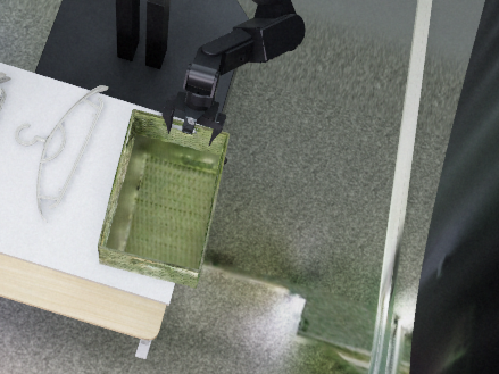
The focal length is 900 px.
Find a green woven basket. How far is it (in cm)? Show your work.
Location: (173, 177)
Endpoints: (112, 185), (214, 211)
Apparent span = √((214 - 112)² + (211 - 185)²) = 105 px
Actual span ≈ 26.2 cm
Distance = focal length · actual span / apparent span = 900 · 26.2 / 105 = 224.6 cm
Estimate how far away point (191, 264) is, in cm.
231.7
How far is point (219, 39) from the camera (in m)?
2.100
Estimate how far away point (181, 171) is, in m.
2.392
